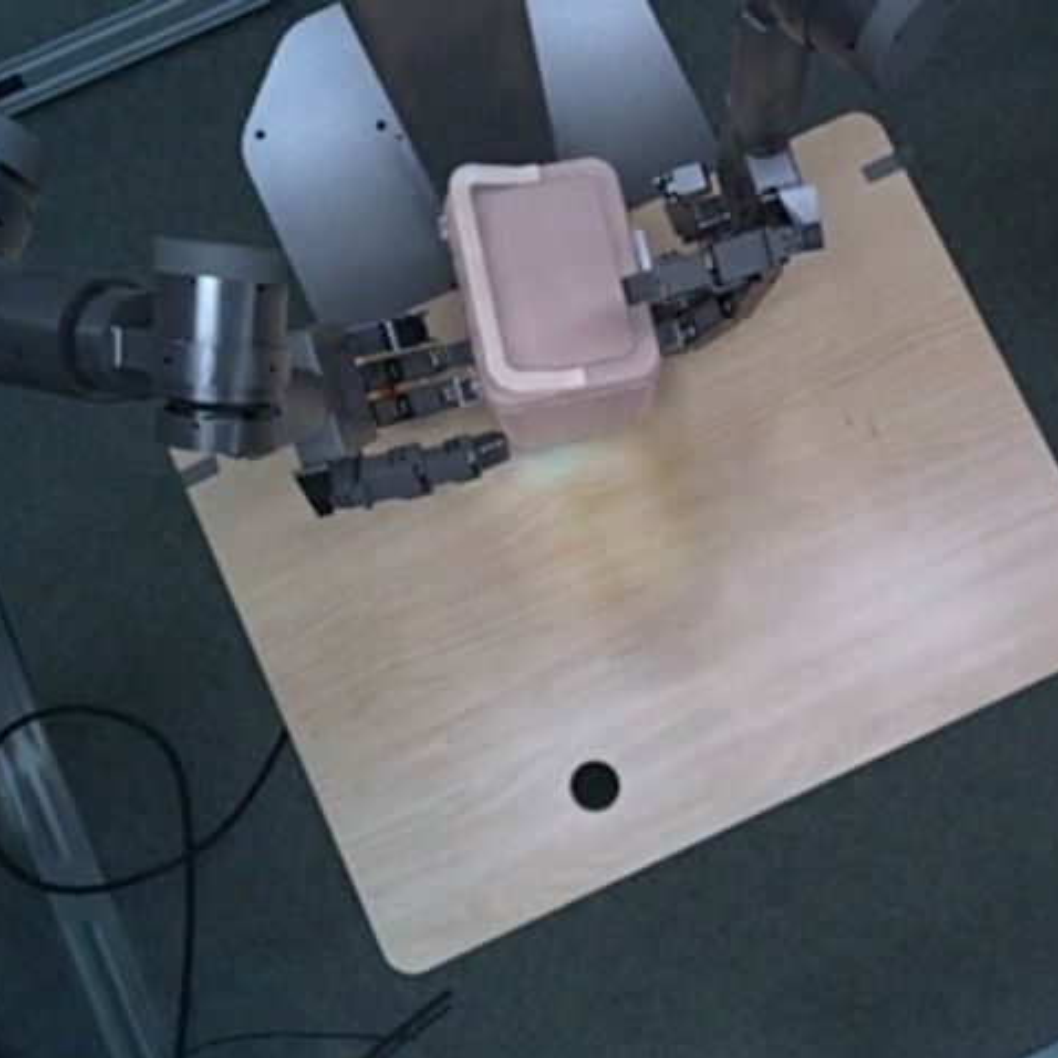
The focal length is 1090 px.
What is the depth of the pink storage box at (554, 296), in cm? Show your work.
Actual size ≈ 24.5 cm
Edges: (528, 166), (583, 435)
Apparent size = √((583 - 528)² + (435 - 166)²) = 275 px
Distance from the camera = focal length × actual size / apparent size = 1090 × 24.5 / 275 = 97.1 cm
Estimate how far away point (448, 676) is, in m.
1.061
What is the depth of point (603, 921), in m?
1.587
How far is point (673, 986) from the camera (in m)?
1.577
